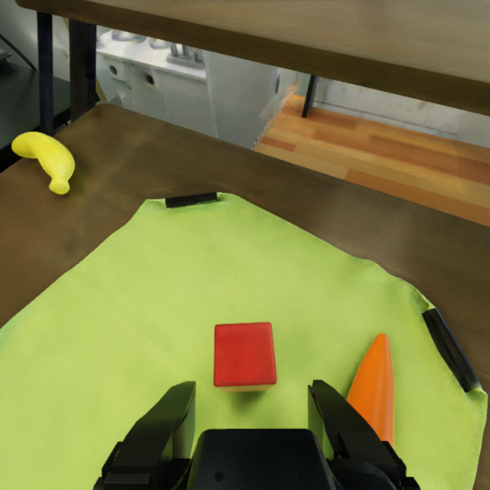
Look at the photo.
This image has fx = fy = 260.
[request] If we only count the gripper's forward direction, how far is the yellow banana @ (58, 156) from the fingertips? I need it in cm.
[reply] It's 13.8 cm.
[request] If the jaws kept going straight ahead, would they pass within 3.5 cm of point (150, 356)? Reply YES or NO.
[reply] NO.
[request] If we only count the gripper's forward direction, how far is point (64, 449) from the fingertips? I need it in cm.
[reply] That'd be 2.4 cm.
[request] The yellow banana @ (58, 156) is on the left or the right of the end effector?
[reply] For the yellow banana @ (58, 156), it's left.
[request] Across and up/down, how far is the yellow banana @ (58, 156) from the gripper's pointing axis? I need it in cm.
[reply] The gripper should go 18.6 cm to the left and 15.3 cm up.
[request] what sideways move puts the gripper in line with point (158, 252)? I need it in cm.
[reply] Should be 7.7 cm to the left.
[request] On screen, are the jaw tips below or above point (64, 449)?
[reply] In the shot, the jaw tips are above point (64, 449).
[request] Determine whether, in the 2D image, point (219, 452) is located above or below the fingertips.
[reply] In the 2D image, point (219, 452) is below the fingertips.
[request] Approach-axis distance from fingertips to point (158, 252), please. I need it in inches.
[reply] 4.0 in in the pointing direction.
